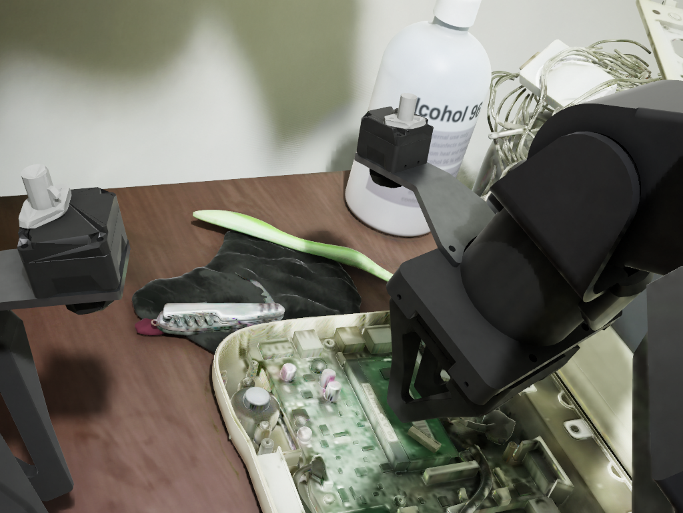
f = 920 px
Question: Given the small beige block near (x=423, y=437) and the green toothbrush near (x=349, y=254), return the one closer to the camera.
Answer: small beige block

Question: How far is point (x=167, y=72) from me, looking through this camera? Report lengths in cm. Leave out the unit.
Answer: 67.5

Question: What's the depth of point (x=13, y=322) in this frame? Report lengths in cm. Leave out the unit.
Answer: 32.4

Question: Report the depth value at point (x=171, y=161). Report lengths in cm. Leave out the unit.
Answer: 73.0

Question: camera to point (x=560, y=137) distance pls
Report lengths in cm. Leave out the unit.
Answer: 32.1

